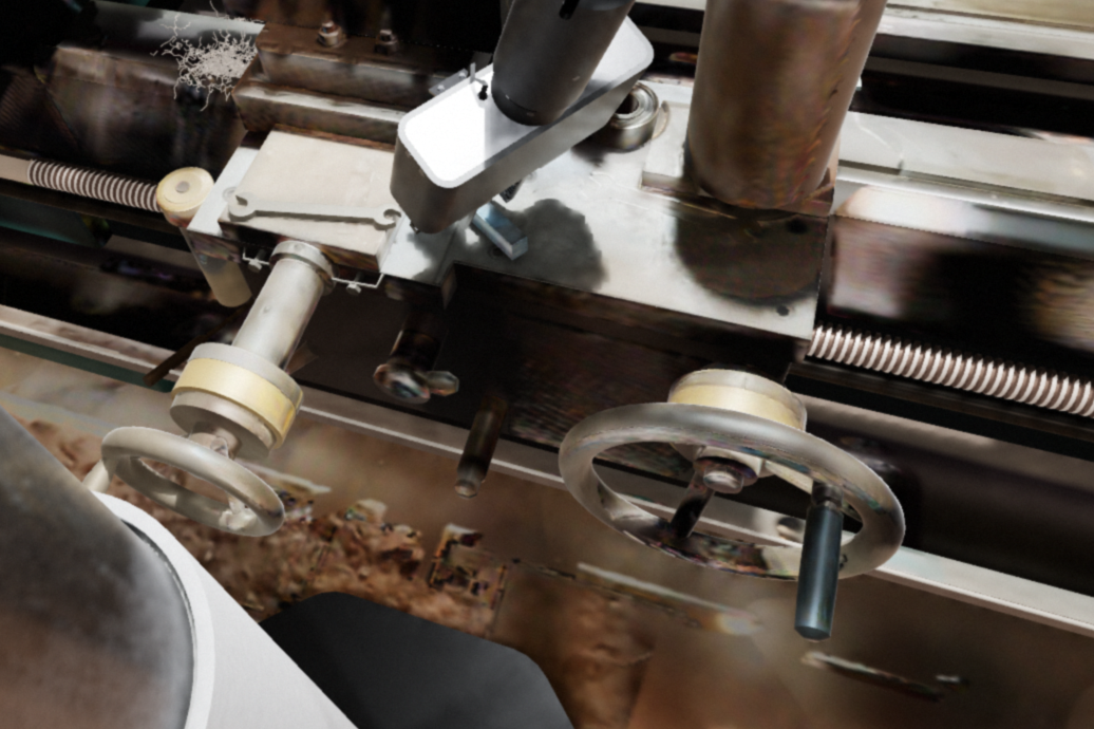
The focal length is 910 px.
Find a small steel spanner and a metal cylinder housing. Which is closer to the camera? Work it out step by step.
Small steel spanner: at (375, 215), depth ≈ 60.5 cm
Metal cylinder housing: at (824, 33), depth ≈ 46.2 cm
Comparison: 46.2 < 60.5
Answer: metal cylinder housing
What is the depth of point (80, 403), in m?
1.42
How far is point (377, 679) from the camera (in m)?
1.10
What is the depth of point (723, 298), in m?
0.57
